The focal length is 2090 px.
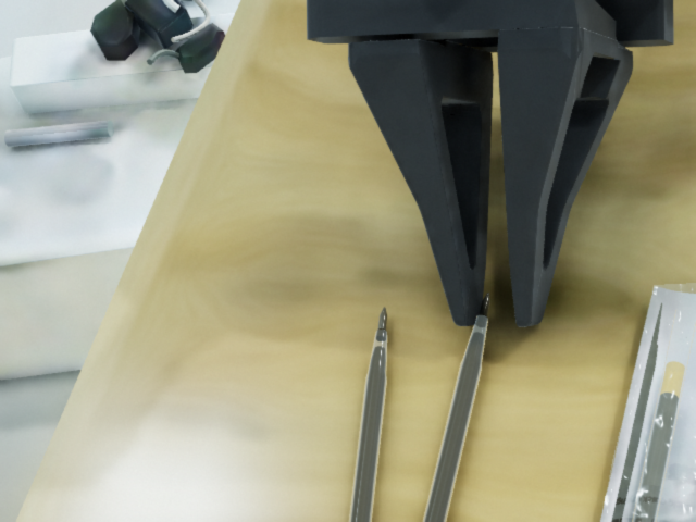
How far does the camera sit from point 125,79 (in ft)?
4.868

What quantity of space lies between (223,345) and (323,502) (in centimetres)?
6.4

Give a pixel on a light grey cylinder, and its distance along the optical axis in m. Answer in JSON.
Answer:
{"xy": [87, 134], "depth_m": 1.485}

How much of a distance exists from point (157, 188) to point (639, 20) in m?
0.918

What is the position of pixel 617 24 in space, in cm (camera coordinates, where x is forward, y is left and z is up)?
(55.1, -7.1, 6.2)

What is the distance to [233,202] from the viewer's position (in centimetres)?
61.1

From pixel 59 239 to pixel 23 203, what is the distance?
5.1 centimetres

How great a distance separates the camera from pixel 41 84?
1.499m

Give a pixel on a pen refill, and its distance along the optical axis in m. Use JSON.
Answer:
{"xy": [371, 387], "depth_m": 0.547}

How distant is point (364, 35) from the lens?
1.719ft

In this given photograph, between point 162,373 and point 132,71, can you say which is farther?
point 132,71

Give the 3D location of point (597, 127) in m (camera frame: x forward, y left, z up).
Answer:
(0.556, -0.066, 0.035)

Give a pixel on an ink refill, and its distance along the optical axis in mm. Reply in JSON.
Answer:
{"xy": [459, 425], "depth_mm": 532}

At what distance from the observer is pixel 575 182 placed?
1.817 ft

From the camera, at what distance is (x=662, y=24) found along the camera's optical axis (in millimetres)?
548

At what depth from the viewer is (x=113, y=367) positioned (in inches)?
22.96

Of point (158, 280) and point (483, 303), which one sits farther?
point (158, 280)

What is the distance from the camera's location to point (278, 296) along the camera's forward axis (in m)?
0.583

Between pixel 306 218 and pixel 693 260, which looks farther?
pixel 306 218

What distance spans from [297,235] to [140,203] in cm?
85.3
